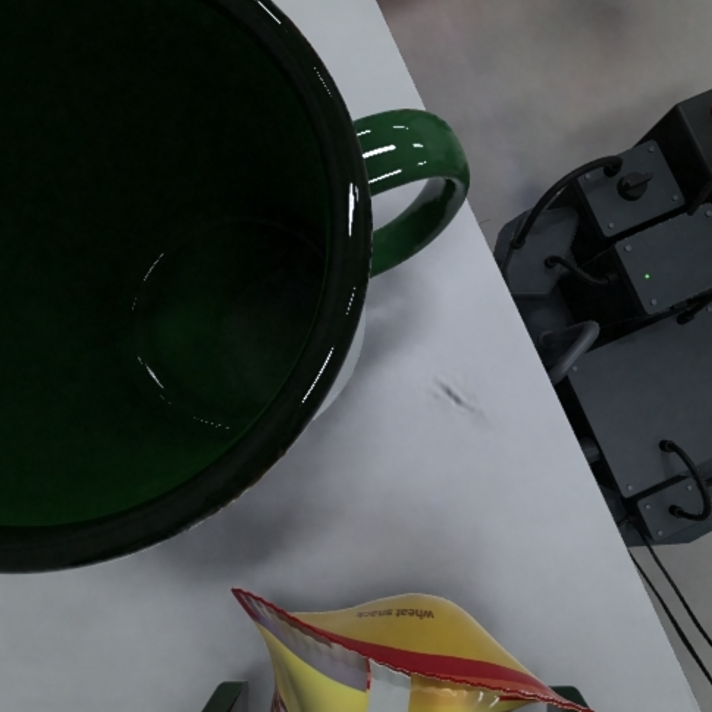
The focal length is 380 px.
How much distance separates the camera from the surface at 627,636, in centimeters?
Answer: It's 11 cm away.
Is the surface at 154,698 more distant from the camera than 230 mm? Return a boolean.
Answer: False
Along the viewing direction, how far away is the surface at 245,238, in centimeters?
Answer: Maybe 13 cm.
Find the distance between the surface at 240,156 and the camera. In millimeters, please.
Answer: Roughly 104 mm.
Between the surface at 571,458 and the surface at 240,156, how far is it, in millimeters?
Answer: That's roughly 133 mm.
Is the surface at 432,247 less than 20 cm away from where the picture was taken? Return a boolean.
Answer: True
